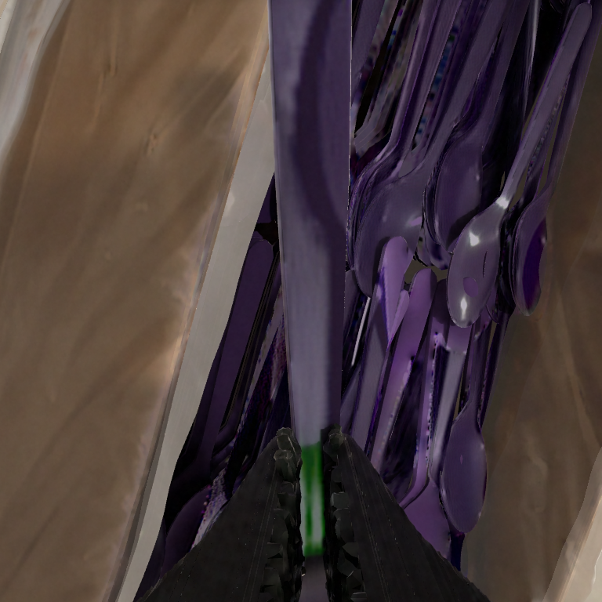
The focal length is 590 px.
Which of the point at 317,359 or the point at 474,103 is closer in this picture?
the point at 317,359

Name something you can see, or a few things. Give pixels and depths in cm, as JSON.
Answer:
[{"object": "bare spoon", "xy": [481, 227], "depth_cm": 25.7}]

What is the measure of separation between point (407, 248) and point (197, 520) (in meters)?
0.142

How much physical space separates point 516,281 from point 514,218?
0.030 m

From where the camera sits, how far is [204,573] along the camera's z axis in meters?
0.055

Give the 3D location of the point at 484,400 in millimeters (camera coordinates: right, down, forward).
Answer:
(89, 48, 283)

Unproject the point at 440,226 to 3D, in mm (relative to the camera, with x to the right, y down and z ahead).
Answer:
(60, -32, 253)

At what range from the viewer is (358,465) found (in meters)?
0.081

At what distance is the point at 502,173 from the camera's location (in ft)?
0.961

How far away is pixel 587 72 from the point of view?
0.267 metres

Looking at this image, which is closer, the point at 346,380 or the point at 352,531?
the point at 352,531

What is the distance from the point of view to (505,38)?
24.7 cm

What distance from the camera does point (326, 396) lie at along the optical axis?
0.089 m

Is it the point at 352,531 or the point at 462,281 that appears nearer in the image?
the point at 352,531

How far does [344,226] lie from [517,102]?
22.2 centimetres

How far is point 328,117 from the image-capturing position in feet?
0.265

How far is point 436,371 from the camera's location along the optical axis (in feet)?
0.859
